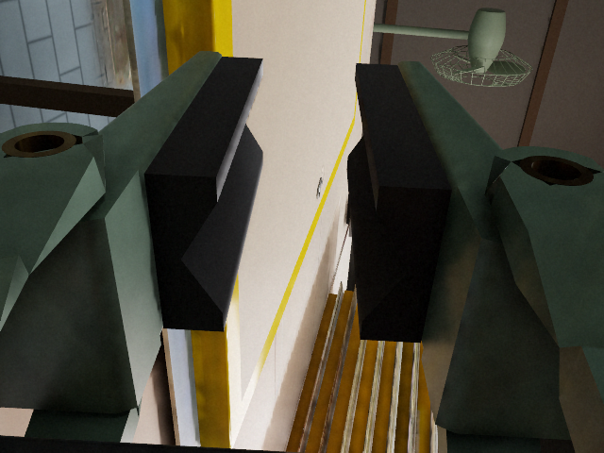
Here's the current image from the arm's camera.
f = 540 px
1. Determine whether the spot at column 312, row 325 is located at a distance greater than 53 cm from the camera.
Yes
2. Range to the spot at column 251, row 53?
21.0 cm, roughly.
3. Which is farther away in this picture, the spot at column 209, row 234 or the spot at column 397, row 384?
The spot at column 397, row 384 is more distant.
